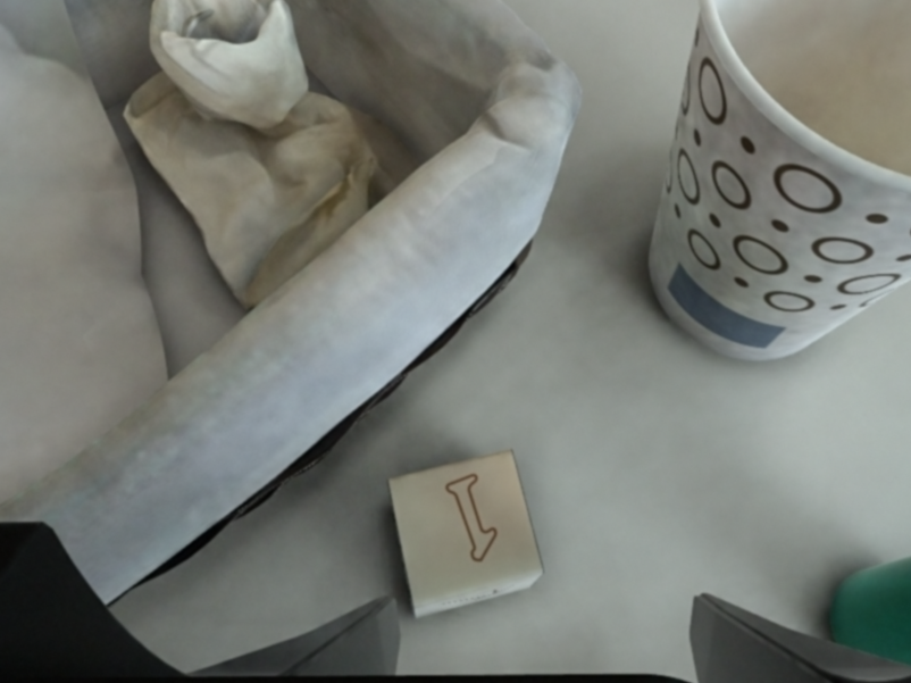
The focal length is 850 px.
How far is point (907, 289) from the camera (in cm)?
26.6
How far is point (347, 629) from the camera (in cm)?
12.3
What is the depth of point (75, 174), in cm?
21.9
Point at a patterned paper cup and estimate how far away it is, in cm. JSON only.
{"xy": [836, 171], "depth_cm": 15.0}
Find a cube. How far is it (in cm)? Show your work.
Pixel: (442, 531)
Edge pixels: (446, 464), (480, 599)
Apparent size = √((480 - 446)² + (599 - 464)²) = 139 px
Real size ≈ 3.4 cm
Depth = focal length · real size / apparent size = 850 · 3.4 / 139 = 20.8 cm
